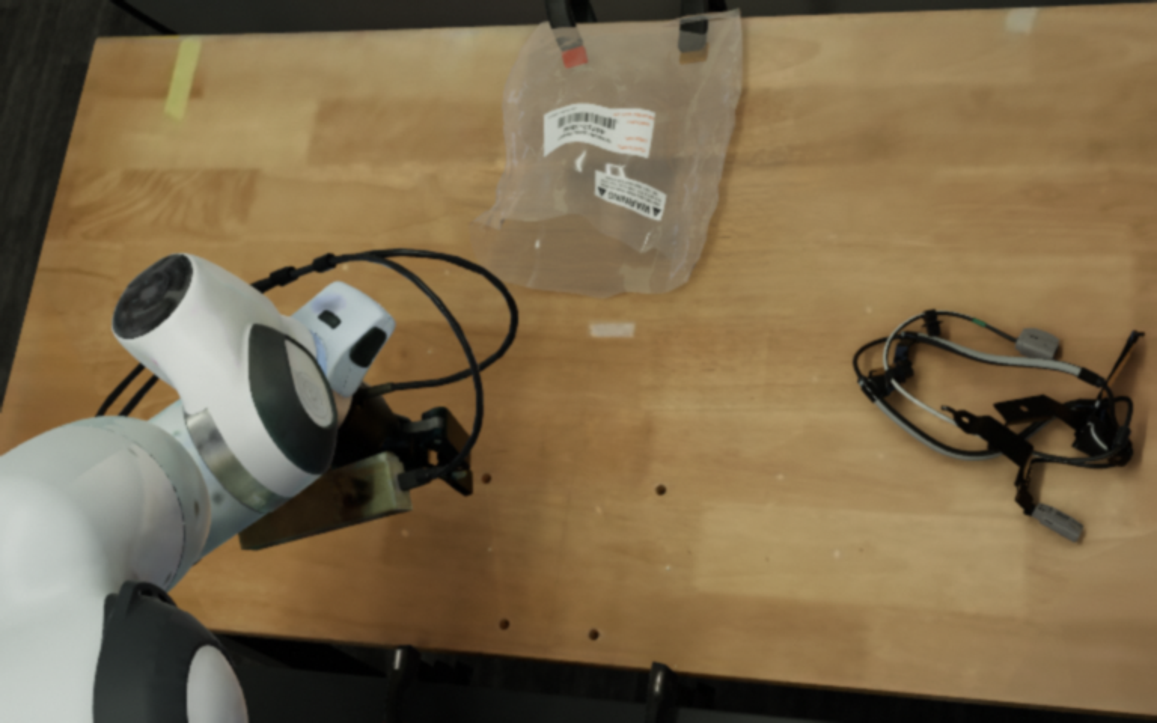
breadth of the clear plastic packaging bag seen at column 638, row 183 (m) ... 0.2
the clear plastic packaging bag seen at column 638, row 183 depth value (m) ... 1.7
